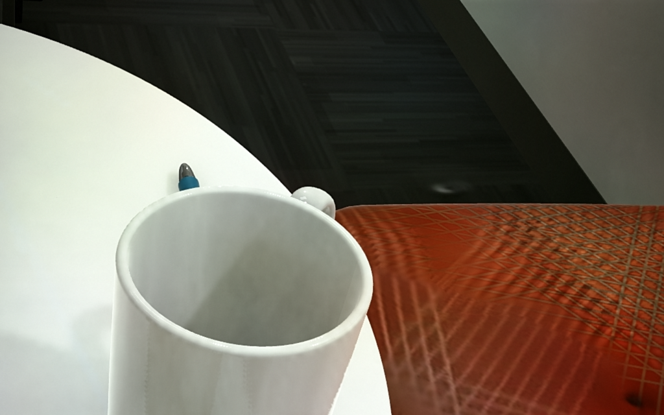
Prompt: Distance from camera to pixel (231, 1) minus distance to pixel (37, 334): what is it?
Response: 1.79 meters

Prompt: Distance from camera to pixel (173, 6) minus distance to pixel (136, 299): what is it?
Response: 1.87 meters

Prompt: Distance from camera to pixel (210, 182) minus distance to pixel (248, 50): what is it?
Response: -1.54 meters

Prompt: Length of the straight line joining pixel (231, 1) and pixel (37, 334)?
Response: 1.85 meters

